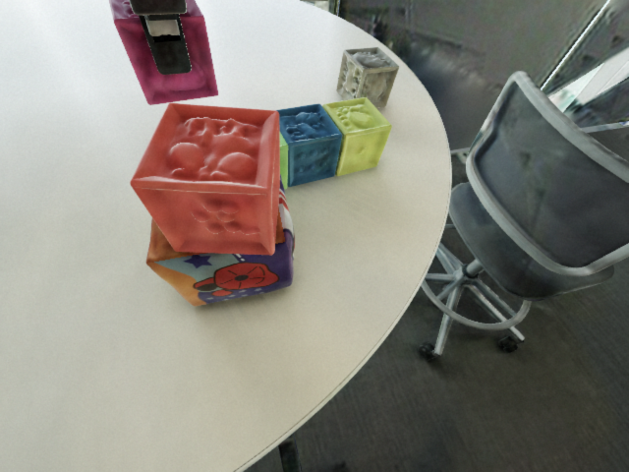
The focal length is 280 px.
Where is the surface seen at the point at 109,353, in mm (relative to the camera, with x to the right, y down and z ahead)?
(-142, 81, 192)

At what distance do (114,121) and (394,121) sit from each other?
350 millimetres

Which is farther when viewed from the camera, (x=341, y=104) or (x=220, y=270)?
(x=341, y=104)

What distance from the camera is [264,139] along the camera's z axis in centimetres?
12.8

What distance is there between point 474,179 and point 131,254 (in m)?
0.862

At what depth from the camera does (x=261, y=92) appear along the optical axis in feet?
1.272

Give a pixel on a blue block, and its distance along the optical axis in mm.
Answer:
(314, 158), 280 mm

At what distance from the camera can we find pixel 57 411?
0.562ft

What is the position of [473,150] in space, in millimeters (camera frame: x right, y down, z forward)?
(465, -249, 811)

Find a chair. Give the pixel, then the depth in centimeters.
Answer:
(543,181), 60.1 centimeters

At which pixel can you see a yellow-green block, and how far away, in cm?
(372, 126), 28.1 cm

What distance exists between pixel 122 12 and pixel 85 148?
176 mm

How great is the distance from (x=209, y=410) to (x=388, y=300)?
0.152m

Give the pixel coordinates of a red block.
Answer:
[200,155]

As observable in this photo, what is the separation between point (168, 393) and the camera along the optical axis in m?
0.182

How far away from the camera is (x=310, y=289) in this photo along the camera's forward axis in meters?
0.232

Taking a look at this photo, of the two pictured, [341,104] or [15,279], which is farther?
[341,104]

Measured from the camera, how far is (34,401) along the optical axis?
6.81 inches

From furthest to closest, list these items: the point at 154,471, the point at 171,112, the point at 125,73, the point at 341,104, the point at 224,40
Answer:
the point at 224,40
the point at 125,73
the point at 341,104
the point at 154,471
the point at 171,112

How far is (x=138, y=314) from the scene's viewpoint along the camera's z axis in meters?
0.208

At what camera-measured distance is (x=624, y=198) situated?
48.7 centimetres

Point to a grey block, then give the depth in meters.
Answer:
(354, 80), 0.364 meters

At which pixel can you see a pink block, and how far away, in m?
[201,68], 0.211 m
